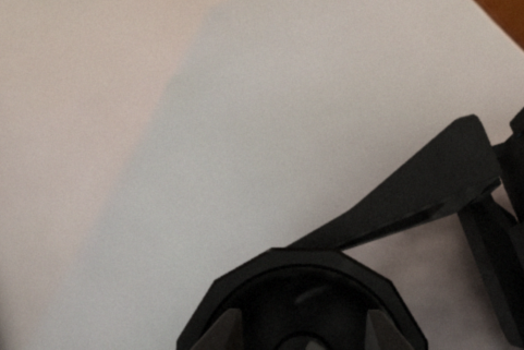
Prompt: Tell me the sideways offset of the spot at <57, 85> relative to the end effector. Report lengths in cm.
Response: 12.4cm to the left

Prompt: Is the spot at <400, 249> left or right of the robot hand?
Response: right

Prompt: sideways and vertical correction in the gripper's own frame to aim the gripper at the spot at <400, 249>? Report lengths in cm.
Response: 4.1cm to the right / 4.6cm down

